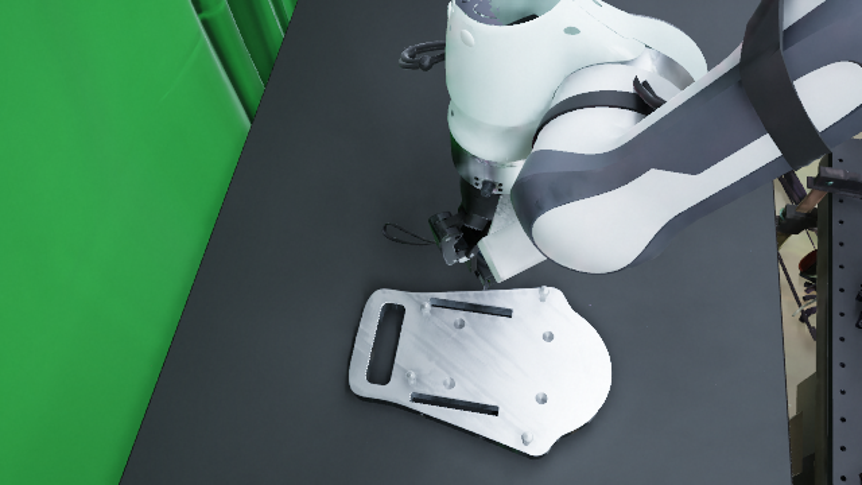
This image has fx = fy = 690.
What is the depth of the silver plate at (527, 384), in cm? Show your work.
True size ≈ 28.1 cm
Edge pixels: (363, 311), (607, 395)
Size in pixels = √((607 - 363)² + (395 - 311)²) = 258 px
Distance from the camera = focal length · true size / size in pixels = 690 · 28.1 / 258 = 75.2 cm
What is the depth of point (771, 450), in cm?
70.4
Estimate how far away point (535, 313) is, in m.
0.770
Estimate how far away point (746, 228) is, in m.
0.825
